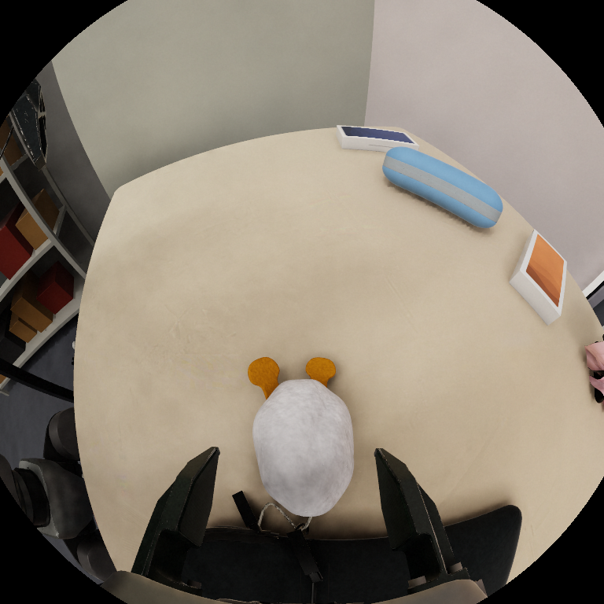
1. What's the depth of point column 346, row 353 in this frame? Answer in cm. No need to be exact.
That's 20 centimeters.
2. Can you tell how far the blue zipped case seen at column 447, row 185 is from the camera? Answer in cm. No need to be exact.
The blue zipped case seen at column 447, row 185 sits about 26 centimeters away.
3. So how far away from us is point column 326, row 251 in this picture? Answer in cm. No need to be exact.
Roughly 26 centimeters.
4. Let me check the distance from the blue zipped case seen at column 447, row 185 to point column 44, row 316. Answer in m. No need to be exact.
1.92 meters
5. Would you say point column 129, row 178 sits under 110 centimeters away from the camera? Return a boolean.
True
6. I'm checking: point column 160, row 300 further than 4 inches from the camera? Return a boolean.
True
